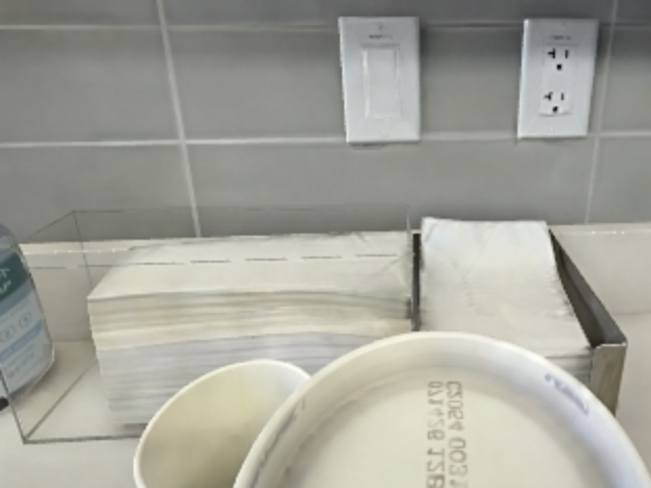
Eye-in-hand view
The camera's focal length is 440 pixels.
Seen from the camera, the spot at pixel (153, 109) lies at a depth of 43.1 centimetres.
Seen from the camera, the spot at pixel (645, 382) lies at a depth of 37.0 centimetres.
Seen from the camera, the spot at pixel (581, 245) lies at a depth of 41.1 centimetres.
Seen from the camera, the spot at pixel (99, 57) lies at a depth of 41.6 centimetres.
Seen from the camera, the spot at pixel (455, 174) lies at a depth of 41.2 centimetres.
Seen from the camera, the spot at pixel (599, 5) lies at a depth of 30.8 centimetres.
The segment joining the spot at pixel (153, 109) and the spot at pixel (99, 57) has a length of 6.0 centimetres.
